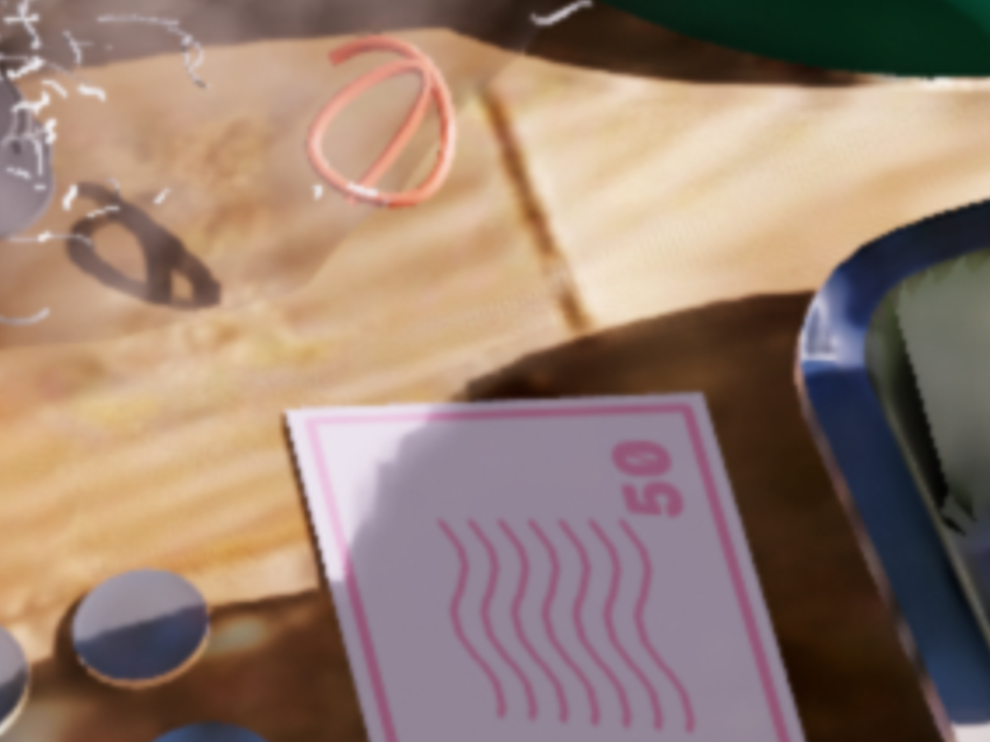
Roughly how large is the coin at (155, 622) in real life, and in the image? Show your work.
Real size: about 2.2 cm
Edge pixels: (77, 649), (206, 606)
Size in the image = sqrt((206 - 77)^2 + (649 - 606)^2) = 136 px
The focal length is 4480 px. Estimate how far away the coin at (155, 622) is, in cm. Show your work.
Distance from the camera = focal length * real size / size in the image = 4480 * 2.2 / 136 = 72.5 cm
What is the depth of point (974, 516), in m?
0.736
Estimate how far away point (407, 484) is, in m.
0.758
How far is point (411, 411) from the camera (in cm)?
77.0
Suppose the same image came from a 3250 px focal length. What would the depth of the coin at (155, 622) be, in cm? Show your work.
Distance from the camera = focal length * real size / size in the image = 3250 * 2.2 / 136 = 52.6 cm
